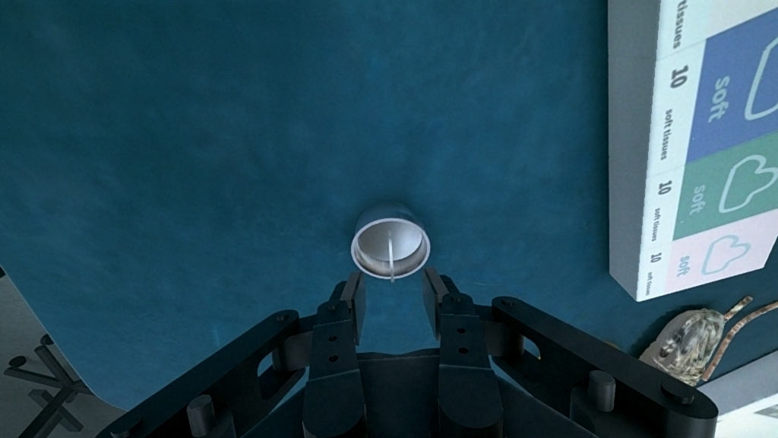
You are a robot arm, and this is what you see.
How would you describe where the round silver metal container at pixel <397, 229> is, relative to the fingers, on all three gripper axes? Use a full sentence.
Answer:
In the tool frame, the round silver metal container at pixel <397, 229> is offset from the fingertips by 0.4 centimetres to the right, 2.6 centimetres up and 3.8 centimetres forward.
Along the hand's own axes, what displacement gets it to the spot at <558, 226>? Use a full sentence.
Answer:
Measured from the fingertips in the end effector's frame, the spot at <558, 226> lies 11.9 centimetres to the right, 2.5 centimetres up and 4.9 centimetres forward.
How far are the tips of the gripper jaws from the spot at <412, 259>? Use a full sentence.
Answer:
The gap between the jaw tips and the spot at <412, 259> is about 4.4 centimetres.
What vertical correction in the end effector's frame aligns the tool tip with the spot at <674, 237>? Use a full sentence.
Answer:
For the arm to point straight at the spot at <674, 237>, its up/down shift in the gripper frame is 2.5 centimetres up.
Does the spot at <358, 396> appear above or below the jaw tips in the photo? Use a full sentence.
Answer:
The spot at <358, 396> appears below the jaw tips in the photo.
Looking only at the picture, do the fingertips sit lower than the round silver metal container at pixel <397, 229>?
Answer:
Yes.
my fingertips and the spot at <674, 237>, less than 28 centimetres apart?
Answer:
yes
